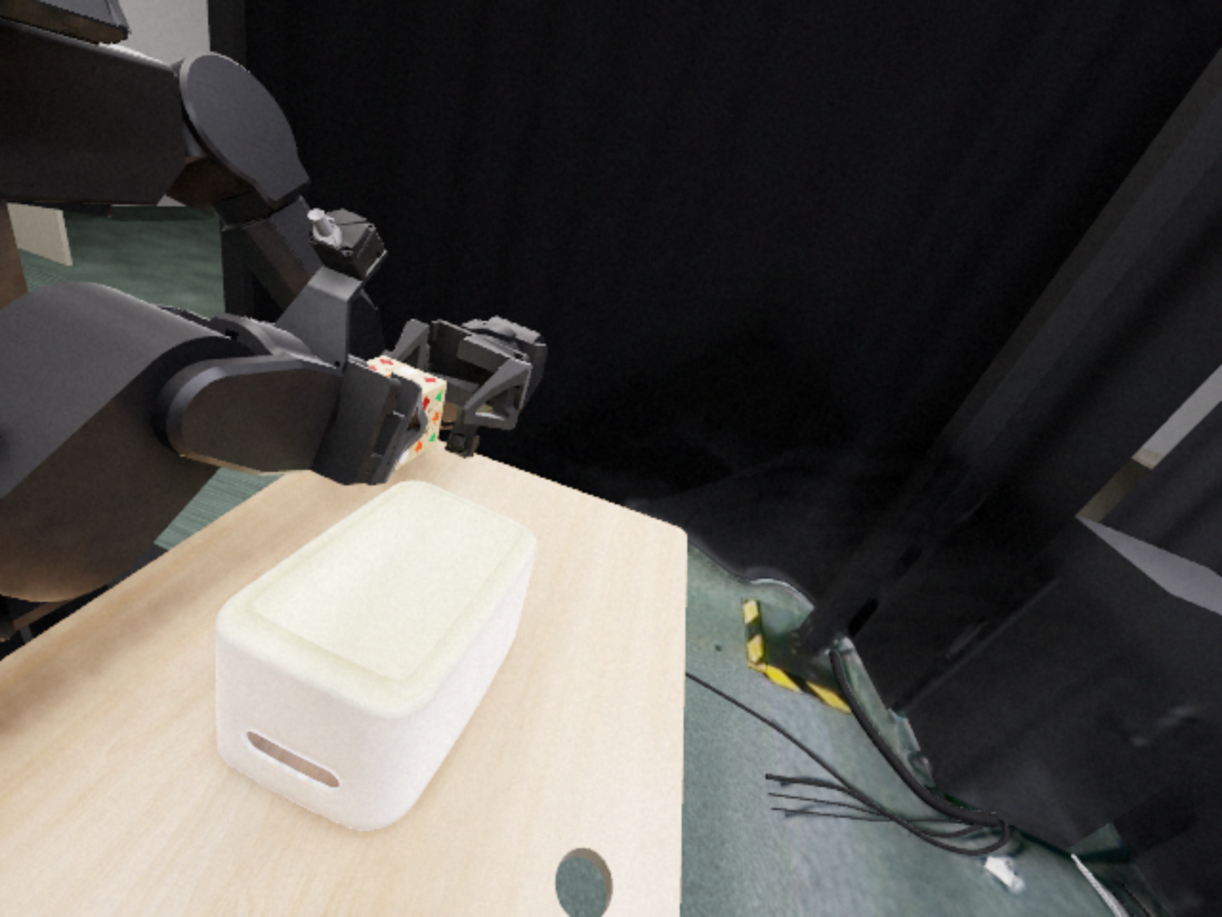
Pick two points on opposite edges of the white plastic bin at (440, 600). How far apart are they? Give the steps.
Real size ≈ 22.0 cm
Opposite edges: (259, 579), (479, 704)
Apparent size = √((479 - 259)² + (704 - 579)²) = 253 px
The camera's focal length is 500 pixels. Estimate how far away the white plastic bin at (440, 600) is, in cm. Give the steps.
Distance = focal length · real size / apparent size = 500 · 22.0 / 253 = 43.5 cm
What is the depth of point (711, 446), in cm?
181.5
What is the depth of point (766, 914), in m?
1.02
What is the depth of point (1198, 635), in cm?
98.7
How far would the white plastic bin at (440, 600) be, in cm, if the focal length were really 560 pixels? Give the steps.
Distance = focal length · real size / apparent size = 560 · 22.0 / 253 = 48.7 cm
